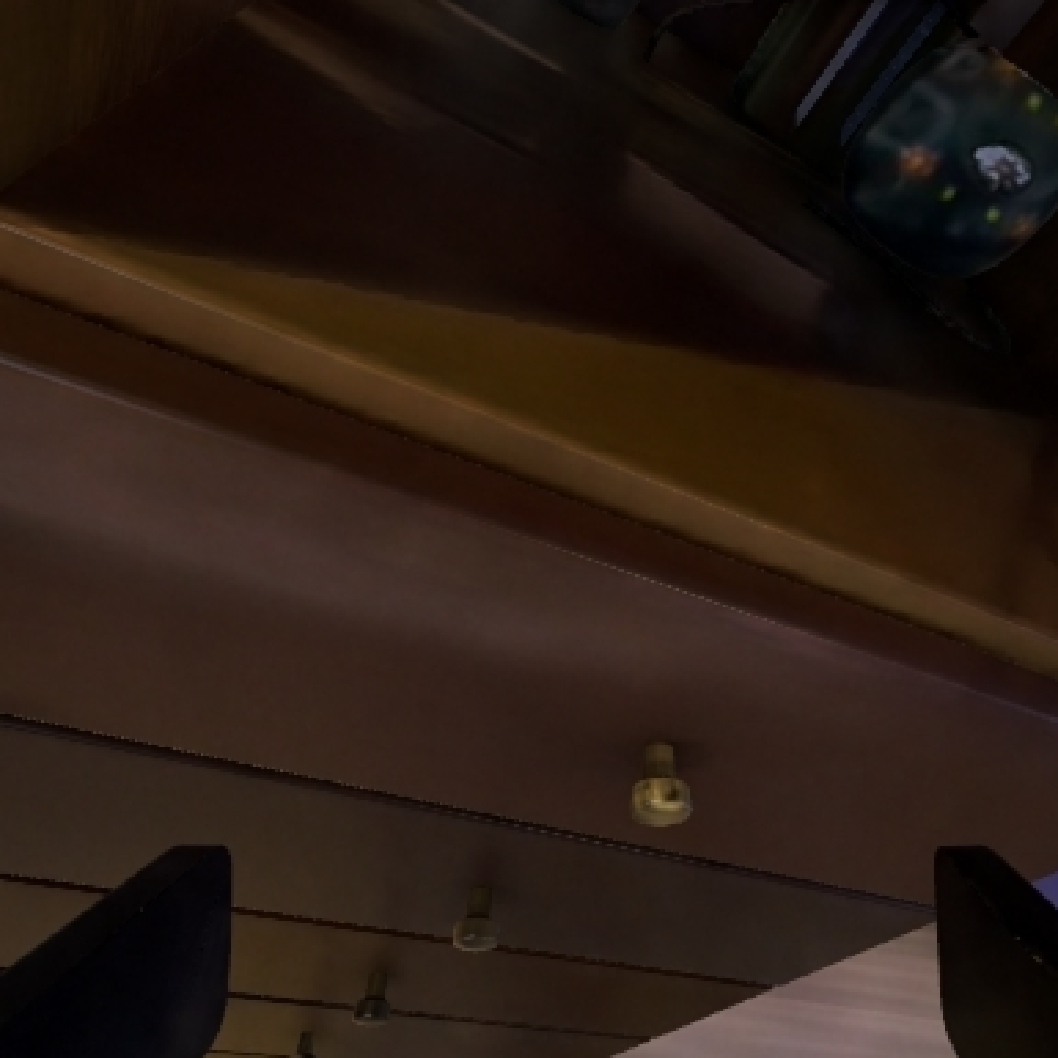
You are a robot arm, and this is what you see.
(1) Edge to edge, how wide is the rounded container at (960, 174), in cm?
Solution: 9.6 cm
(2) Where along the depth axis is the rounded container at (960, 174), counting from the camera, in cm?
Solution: 34.5 cm
